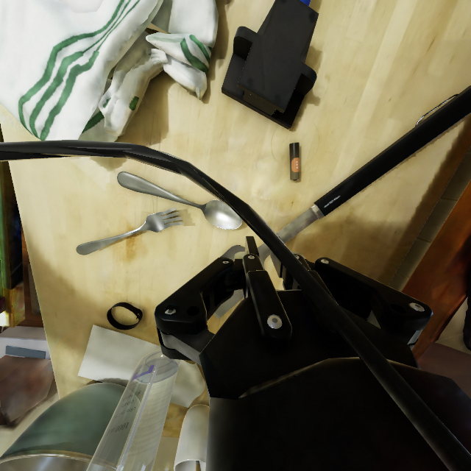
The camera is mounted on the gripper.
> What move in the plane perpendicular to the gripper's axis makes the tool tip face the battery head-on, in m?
Right 0.062 m; up 0.059 m
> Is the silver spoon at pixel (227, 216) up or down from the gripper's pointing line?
Down
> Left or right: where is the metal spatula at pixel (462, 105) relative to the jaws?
Right
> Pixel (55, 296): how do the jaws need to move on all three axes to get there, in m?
Left 0.358 m; down 0.163 m; forward 0.123 m
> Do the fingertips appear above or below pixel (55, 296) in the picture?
Above
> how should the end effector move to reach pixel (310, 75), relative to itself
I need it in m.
Right 0.059 m; up 0.157 m; forward 0.092 m
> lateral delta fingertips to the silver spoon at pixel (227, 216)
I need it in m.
Left 0.034 m
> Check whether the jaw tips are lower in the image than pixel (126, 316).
No
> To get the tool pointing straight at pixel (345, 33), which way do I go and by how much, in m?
Right 0.112 m; up 0.213 m
